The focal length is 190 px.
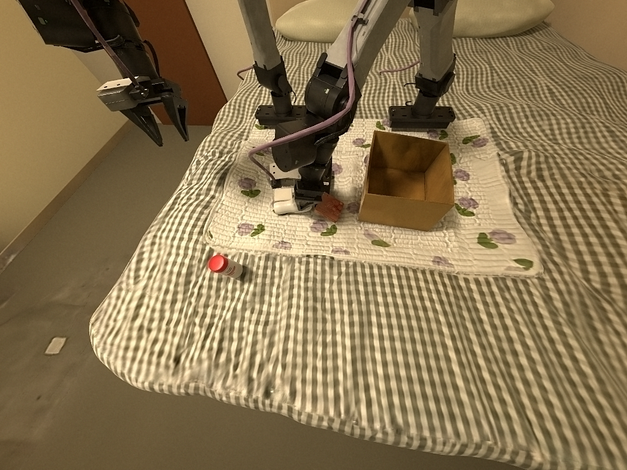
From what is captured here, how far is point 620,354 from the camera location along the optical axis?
12.92 inches

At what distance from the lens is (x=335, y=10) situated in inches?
37.15

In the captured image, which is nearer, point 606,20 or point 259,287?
point 259,287

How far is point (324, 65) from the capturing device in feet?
0.95

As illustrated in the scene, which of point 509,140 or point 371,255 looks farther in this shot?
point 509,140

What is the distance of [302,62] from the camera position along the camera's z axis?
91.3 cm

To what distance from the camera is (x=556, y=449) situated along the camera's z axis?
0.915ft

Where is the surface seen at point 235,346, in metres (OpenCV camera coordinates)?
(-0.161, 0.229, 0.383)

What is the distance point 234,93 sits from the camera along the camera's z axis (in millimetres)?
1759

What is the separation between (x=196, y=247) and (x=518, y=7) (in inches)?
66.06

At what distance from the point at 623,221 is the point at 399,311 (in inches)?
20.20

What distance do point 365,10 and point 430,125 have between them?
477 mm

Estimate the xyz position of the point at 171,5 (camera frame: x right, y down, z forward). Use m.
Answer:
(-0.972, -1.572, 1.276)

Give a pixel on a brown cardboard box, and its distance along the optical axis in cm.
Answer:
(411, 180), 55.9 cm

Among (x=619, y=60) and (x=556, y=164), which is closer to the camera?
(x=556, y=164)

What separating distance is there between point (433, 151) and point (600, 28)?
3.754ft

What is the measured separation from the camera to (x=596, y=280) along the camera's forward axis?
0.38 m

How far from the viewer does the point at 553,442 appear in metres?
0.28
